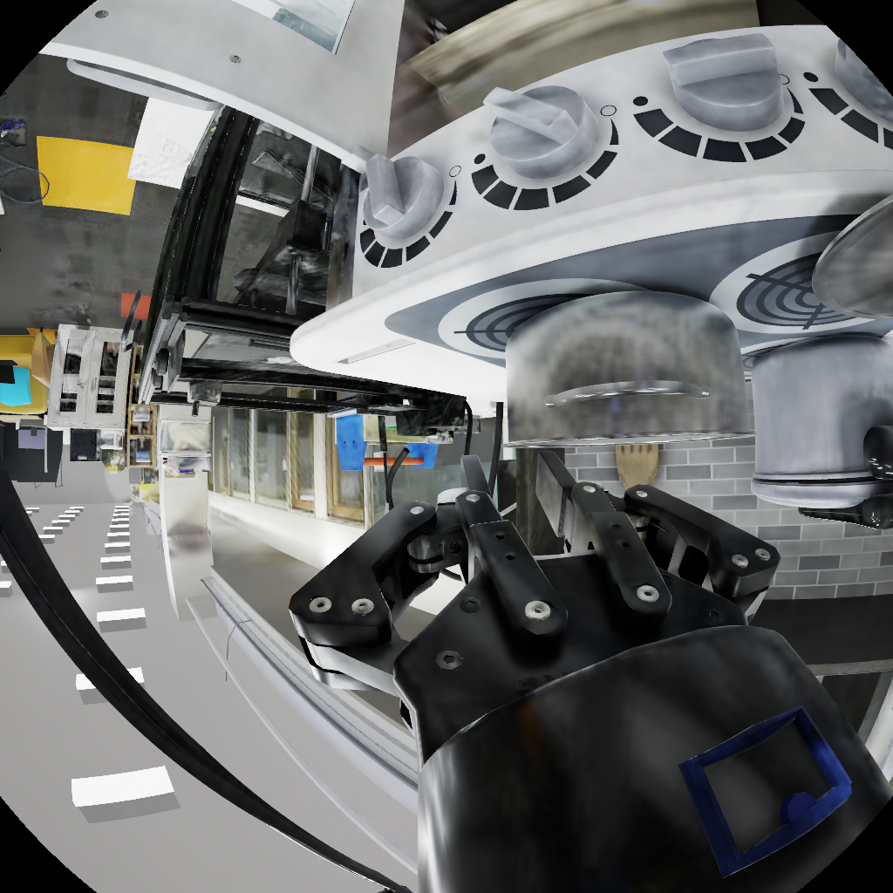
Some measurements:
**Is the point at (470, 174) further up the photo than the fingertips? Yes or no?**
Yes.

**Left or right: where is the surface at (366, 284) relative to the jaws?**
Left.

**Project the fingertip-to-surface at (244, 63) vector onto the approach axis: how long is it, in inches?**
About 0.4 inches.

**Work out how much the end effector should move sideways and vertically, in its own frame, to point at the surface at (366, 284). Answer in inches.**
Left by 2.6 inches, up by 3.3 inches.

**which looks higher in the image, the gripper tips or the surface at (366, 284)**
The surface at (366, 284).

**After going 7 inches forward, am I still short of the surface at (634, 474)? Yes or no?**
No.

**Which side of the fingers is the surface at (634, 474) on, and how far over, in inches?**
Right by 5.9 inches.

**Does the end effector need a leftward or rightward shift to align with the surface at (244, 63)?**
Left.

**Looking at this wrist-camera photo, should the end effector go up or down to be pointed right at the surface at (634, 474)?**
Down.

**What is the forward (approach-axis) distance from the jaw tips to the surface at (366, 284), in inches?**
About 1.4 inches.

